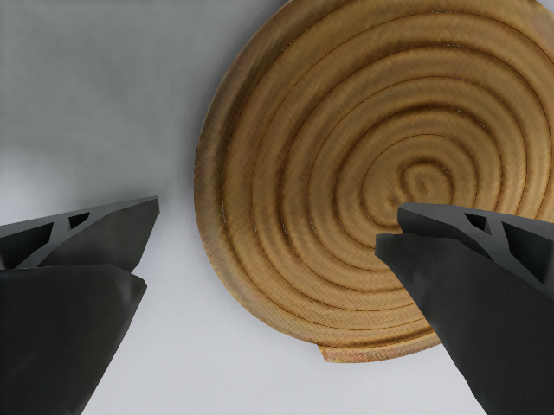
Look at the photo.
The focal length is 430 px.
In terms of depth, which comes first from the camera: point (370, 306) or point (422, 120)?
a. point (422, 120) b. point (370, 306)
a.
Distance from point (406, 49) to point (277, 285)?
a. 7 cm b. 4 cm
a.
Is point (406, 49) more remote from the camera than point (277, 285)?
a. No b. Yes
a.
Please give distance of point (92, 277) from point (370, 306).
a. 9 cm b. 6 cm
a.
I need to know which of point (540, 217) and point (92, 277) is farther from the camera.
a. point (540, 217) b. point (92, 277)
a.
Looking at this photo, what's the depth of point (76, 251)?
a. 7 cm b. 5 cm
a.
